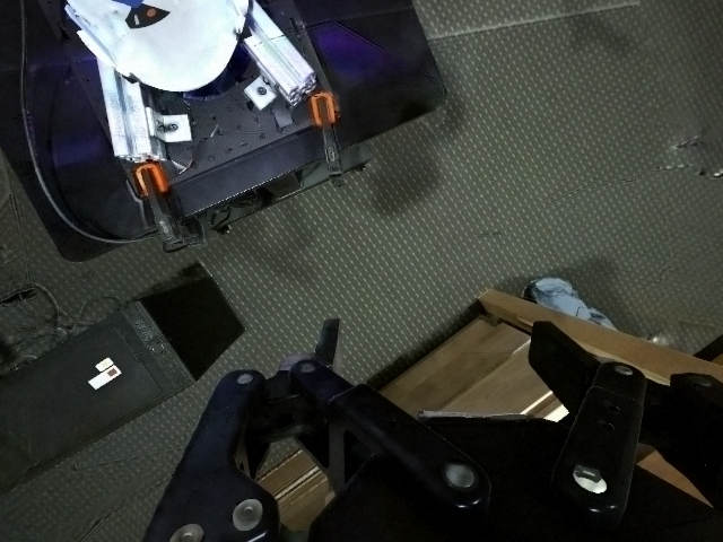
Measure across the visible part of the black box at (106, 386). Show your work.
True size: about 23.2 cm
Edges: (76, 335), (128, 423)
Size in the image = sqrt((128 - 76)^2 + (423 - 335)^2) = 102 px
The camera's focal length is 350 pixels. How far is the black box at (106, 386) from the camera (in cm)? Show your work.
Depth = focal length * true size / size in the image = 350 * 23.2 / 102 = 79.6 cm
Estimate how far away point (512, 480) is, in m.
0.074
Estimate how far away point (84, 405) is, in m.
0.793
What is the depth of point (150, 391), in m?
0.802
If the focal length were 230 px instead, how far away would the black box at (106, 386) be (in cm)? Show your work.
Depth = focal length * true size / size in the image = 230 * 23.2 / 102 = 52.3 cm
